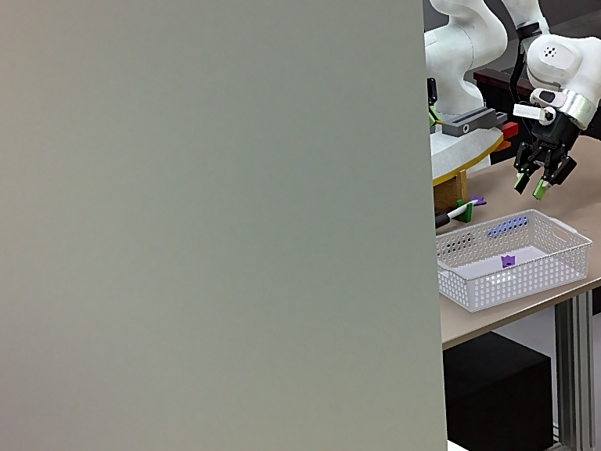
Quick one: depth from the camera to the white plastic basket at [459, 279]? Around 4.34 metres
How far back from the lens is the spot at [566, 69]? Around 4.71 metres
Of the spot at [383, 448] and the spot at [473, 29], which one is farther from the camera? The spot at [473, 29]
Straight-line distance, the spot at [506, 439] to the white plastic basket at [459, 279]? Around 0.99 metres
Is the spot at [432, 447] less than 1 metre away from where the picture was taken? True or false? False
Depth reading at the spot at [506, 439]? Around 5.24 metres
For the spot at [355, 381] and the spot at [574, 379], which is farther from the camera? The spot at [574, 379]
